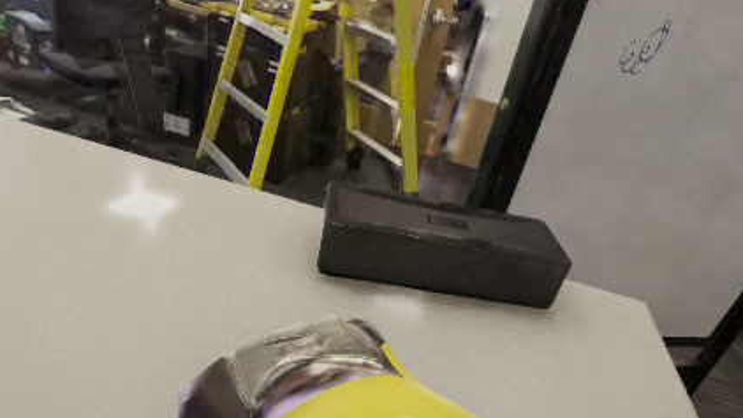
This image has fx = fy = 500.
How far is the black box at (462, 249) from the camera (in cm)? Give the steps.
Physical size ≈ 12.2 cm
Opposite edges: (320, 226), (570, 268)
Size in the image = √((570 - 320)² + (268 - 226)²) = 254 px
Depth = focal length · physical size / size in the image = 500 · 12.2 / 254 = 24.0 cm
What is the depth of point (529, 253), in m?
0.245
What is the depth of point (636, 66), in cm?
62.8
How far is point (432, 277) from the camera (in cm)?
24.4
